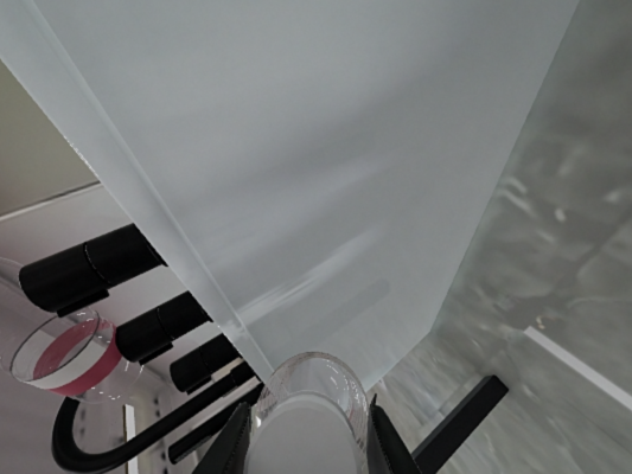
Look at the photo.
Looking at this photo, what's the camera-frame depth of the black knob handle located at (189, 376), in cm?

It's roughly 31.2 centimetres from the lens.

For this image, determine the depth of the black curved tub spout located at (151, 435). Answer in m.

0.351 metres, roughly.

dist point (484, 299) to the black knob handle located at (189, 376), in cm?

71.8 centimetres or so.

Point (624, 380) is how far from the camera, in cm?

48.3 centimetres, roughly.

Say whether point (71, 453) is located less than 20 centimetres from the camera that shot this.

No.

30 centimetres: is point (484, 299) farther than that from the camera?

Yes.

